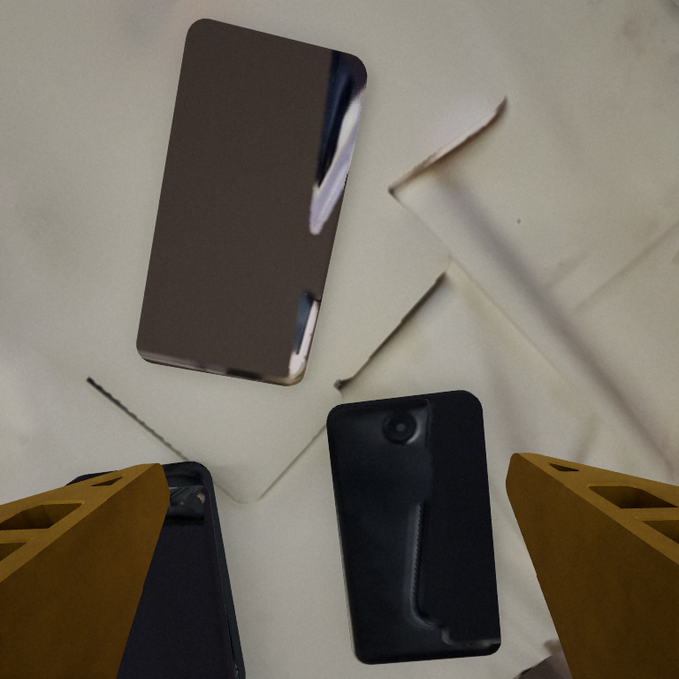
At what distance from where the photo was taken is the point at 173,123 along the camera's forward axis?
0.126 m

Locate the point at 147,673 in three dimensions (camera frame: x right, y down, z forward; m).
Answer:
(-0.084, 0.145, 0.143)

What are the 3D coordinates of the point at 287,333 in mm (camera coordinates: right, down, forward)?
(-22, -2, 137)

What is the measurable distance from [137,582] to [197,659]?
10.3 cm

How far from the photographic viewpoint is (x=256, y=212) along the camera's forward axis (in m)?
0.130

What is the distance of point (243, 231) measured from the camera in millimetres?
132

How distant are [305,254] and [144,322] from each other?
74 mm

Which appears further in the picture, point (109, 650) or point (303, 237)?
point (303, 237)

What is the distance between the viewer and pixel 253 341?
13.8cm

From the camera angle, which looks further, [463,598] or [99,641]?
[463,598]

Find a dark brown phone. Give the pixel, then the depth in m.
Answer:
[236, 275], 0.134 m

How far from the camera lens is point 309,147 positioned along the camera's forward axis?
126 mm

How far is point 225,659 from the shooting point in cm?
14.2

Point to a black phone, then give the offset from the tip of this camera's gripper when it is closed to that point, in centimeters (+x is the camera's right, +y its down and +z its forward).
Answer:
[427, 570], offset (4.1, 7.1, 6.0)

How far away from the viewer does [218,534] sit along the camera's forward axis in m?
0.157

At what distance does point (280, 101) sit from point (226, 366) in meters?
0.106

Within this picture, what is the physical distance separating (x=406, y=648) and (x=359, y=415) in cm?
12.2

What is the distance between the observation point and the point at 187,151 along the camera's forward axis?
128 mm
